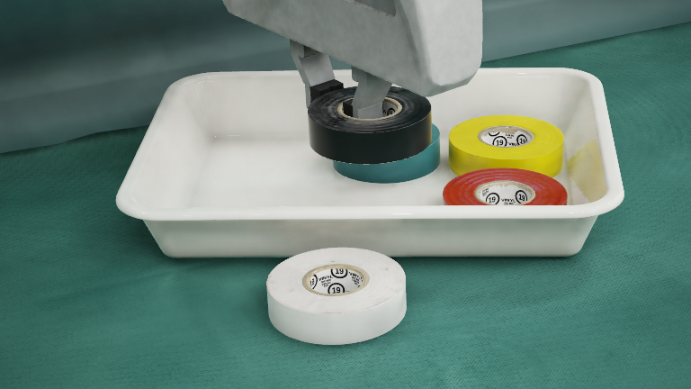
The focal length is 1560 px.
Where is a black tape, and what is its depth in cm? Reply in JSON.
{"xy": [387, 145], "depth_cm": 86.2}
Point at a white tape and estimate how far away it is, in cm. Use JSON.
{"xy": [365, 303], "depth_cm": 82.9}
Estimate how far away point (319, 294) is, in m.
0.841
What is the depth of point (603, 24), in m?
1.229
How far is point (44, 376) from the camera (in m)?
0.814
